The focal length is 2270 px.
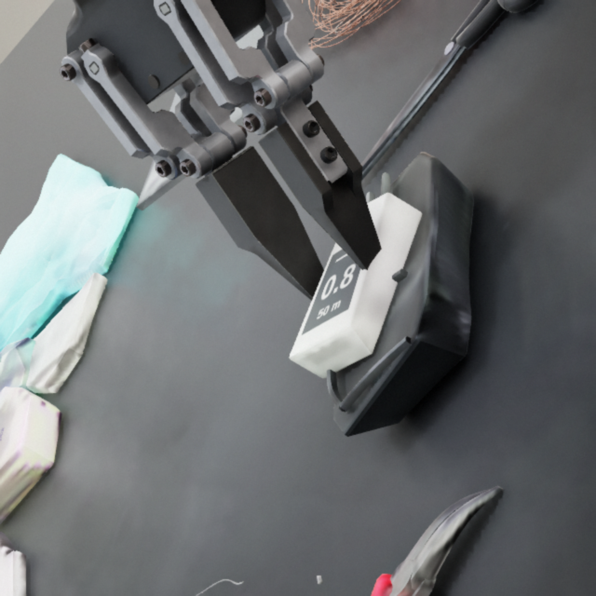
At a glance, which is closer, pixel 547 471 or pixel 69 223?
pixel 547 471

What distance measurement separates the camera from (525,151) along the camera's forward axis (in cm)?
76.4

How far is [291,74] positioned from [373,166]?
17.0cm

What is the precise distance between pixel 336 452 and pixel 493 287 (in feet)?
0.278

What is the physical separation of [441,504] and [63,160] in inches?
27.70

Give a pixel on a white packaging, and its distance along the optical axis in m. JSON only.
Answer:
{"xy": [63, 342], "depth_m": 1.122}

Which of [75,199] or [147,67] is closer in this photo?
[147,67]

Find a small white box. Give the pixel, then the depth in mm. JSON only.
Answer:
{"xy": [344, 320], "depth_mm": 732}

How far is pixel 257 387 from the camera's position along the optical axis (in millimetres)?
871

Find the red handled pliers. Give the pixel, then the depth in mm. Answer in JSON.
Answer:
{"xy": [400, 583], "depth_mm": 647}

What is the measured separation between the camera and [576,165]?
28.43 inches

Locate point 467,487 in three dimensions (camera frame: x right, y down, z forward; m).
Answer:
(0.050, 0.056, 0.670)

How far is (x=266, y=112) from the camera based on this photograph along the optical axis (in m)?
0.722

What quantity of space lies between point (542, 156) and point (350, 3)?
0.844ft

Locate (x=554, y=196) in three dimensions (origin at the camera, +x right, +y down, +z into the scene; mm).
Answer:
(82, -32, 724)

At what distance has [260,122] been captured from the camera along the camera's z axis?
2.371 feet

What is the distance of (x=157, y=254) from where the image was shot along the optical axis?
3.578 ft

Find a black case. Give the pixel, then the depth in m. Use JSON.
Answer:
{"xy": [436, 264], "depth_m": 0.725}

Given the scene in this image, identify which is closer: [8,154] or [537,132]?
[537,132]

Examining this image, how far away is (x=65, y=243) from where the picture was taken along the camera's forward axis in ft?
4.030

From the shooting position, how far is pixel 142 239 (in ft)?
3.702
